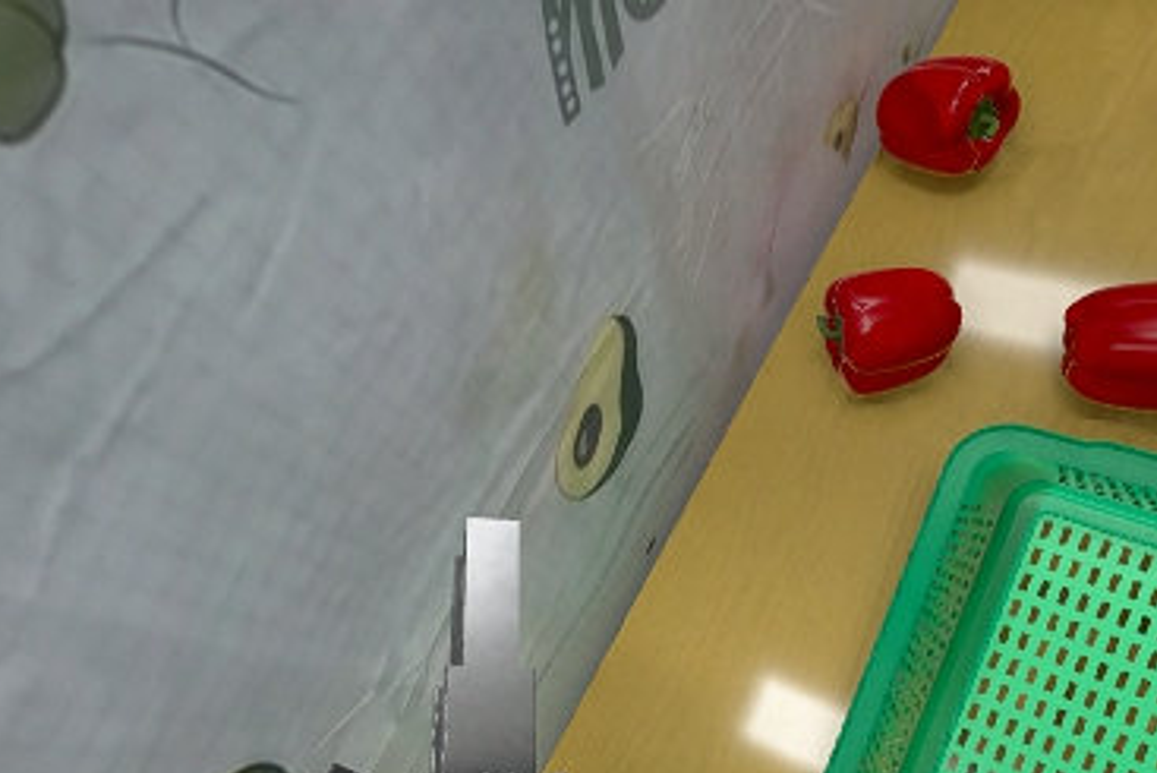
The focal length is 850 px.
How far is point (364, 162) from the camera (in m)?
0.26
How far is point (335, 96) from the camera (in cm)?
24.8
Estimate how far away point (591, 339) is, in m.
0.42
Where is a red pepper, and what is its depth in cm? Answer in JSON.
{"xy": [1114, 351], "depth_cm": 46.6}
